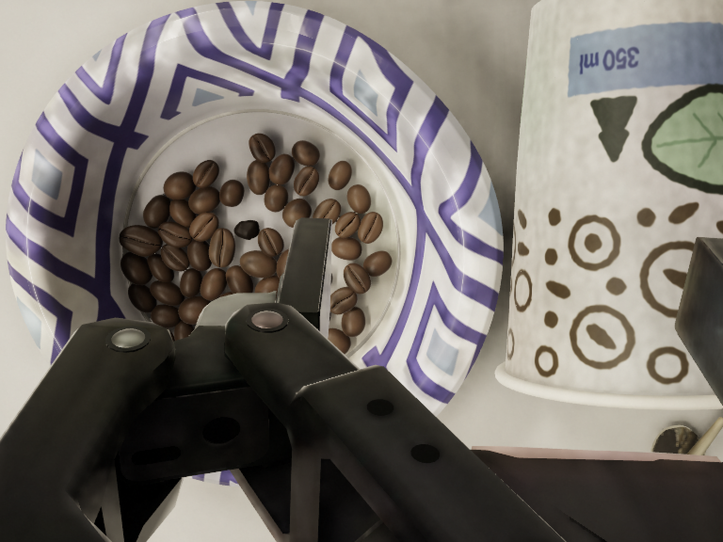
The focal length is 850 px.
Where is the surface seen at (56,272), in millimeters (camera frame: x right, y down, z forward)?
(-96, 0, 267)

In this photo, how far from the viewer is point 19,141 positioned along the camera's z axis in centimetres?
29.7

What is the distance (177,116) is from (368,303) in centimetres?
9.0

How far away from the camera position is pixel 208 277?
293 millimetres

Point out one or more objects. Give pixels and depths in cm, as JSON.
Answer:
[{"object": "coffee bean", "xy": [216, 281], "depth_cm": 29.2}]

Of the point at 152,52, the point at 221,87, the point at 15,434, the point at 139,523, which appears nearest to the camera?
the point at 15,434

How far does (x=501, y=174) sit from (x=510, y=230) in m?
0.020

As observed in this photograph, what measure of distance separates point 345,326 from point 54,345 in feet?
0.311

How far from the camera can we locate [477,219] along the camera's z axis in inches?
10.15

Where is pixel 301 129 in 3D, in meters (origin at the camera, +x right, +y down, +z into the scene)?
(-0.020, -0.048, 0.289)

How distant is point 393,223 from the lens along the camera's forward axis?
29.3 cm

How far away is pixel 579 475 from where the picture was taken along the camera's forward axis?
99 mm

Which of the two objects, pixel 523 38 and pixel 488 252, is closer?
pixel 488 252

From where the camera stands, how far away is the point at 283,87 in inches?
10.63

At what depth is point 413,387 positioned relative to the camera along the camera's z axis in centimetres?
26.6

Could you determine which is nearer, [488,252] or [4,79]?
[488,252]

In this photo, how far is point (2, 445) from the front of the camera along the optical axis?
0.306 ft

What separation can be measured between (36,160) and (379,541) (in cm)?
20.3
